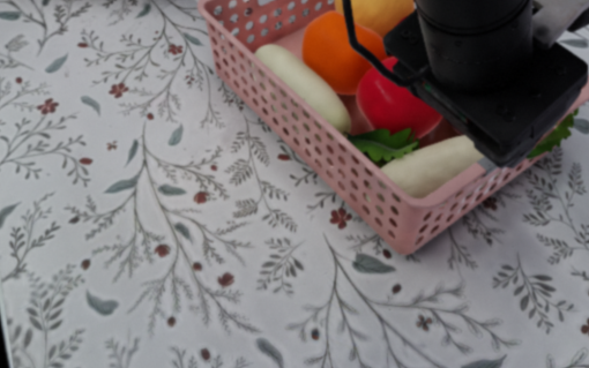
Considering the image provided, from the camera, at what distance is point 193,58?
694 millimetres

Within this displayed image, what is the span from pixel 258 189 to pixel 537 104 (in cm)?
28.7

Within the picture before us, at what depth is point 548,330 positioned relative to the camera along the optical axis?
510 mm

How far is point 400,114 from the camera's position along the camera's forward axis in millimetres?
561

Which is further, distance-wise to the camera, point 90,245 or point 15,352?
point 90,245

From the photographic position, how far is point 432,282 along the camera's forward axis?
1.760 ft

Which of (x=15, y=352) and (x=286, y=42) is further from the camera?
(x=286, y=42)

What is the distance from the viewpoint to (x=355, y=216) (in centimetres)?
57.5

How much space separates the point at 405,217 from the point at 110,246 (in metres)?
0.232

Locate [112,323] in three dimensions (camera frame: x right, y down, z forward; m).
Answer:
(-0.129, 0.099, 0.521)

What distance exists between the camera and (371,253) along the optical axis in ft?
1.814

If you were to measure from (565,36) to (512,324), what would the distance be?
35.0 cm

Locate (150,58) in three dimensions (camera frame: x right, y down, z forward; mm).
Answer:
(-141, -125, 694)

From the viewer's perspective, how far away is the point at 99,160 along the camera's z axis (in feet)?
2.014

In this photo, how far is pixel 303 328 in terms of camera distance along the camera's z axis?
516mm

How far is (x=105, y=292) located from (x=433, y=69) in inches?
11.95

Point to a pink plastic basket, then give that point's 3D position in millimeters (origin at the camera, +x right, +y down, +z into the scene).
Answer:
(348, 159), at (41, -19, 531)

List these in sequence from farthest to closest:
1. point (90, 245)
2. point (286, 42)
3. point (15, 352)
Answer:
point (286, 42) → point (90, 245) → point (15, 352)
